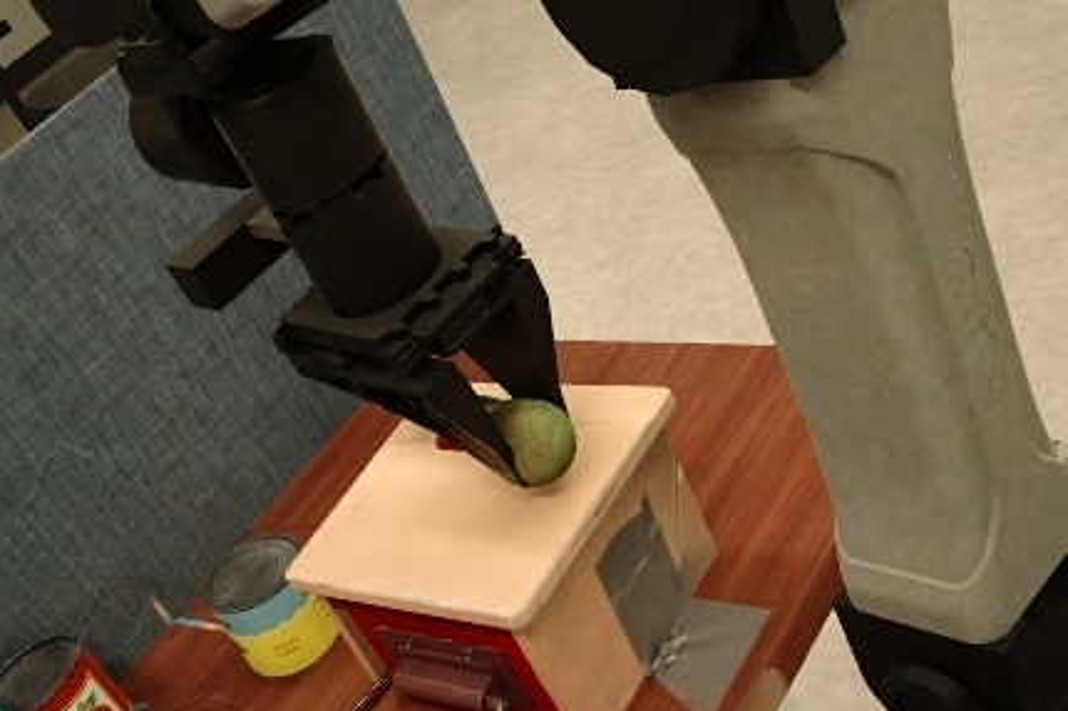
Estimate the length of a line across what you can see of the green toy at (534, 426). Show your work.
Real size ~ 4.0 cm
Endpoints: (520, 398), (561, 476)
Size in the image = sqrt((561 - 520)**2 + (476 - 398)**2) = 88 px
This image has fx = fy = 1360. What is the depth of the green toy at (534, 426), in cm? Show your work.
Distance = focal length * real size / size in the image = 1360 * 4.0 / 88 = 61.8 cm
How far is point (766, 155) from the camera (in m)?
0.340
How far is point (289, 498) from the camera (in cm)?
93.2
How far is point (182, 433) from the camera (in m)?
0.880
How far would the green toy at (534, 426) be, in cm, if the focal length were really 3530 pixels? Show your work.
Distance = focal length * real size / size in the image = 3530 * 4.0 / 88 = 160.5 cm
